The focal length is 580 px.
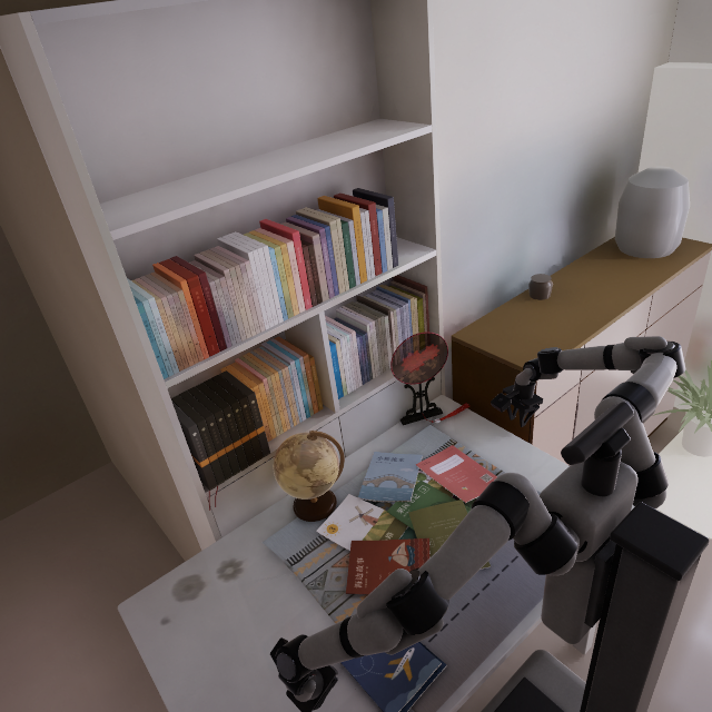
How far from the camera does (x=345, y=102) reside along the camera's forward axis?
68.46 inches

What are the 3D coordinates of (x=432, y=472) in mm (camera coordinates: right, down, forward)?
(244, 372, 1843)

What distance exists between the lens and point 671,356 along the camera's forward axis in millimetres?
1274

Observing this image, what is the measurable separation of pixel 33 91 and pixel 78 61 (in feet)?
0.628

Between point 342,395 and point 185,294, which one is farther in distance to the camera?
point 342,395

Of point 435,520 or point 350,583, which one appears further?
point 435,520

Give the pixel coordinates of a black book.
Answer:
(217,438)

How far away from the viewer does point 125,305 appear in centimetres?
130.9

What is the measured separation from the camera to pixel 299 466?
1.631m

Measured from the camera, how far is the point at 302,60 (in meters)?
1.597

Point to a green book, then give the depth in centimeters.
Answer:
[423, 500], 174.9 centimeters

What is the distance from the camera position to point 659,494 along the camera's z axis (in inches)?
45.49

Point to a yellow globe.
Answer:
[306,476]

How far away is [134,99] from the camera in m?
1.357

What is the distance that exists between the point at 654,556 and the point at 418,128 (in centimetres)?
125.8

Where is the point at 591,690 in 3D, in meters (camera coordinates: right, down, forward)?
(0.538, 0.764, 1.315)

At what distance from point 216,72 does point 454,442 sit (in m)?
1.332

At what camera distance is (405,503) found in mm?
1742

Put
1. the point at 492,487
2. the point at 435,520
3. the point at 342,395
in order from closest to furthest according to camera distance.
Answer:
the point at 492,487 → the point at 435,520 → the point at 342,395

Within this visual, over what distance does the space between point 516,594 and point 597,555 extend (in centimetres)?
45.6
